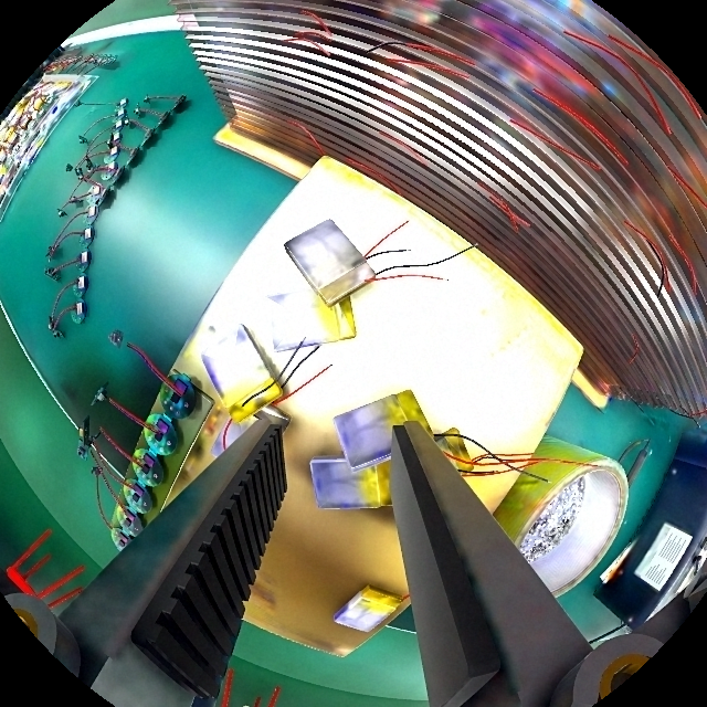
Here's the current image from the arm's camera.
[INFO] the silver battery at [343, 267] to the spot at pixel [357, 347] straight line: 28 mm
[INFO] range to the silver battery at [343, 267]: 92 mm
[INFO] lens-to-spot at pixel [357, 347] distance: 103 mm
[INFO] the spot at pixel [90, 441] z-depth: 101 mm
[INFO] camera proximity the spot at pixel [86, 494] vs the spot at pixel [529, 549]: The spot at pixel [529, 549]
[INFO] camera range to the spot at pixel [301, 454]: 101 mm
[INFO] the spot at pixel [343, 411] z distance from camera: 102 mm
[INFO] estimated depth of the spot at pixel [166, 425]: 91 mm
